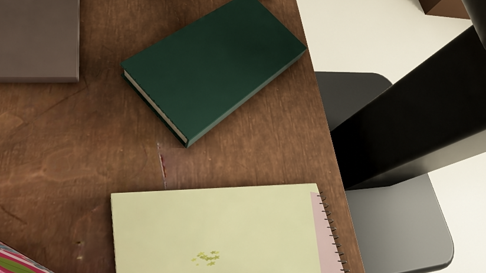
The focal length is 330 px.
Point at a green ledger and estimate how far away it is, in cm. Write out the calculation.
Pixel: (208, 66)
Edge pixels: (185, 26), (245, 101)
Apparent size = √((245 - 185)² + (101 - 26)²) = 96 px
Actual size ≈ 11.0 cm
Depth = focal length × actual size / apparent size = 330 × 11.0 / 96 = 37.8 cm
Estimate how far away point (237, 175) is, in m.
0.343
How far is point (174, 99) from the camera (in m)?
0.335
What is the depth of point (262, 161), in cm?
35.8
